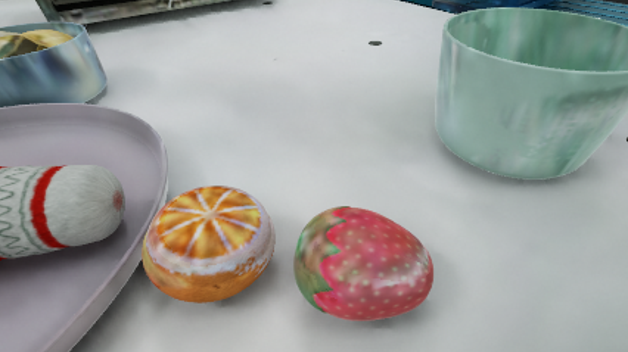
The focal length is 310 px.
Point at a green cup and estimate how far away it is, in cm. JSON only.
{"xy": [496, 71], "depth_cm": 16.7}
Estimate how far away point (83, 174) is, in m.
0.148
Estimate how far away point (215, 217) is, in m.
0.136
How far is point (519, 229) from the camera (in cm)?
17.8
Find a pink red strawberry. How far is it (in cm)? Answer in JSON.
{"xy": [351, 259], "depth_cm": 11.6}
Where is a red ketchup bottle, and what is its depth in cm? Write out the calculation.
Location: (86, 202)
Edge pixels: (49, 165), (49, 251)
Apparent span = 251 − 165 = 86 px
True span ≈ 4.1 cm
Distance = focal length × true span / apparent span = 310 × 4.1 / 86 = 14.8 cm
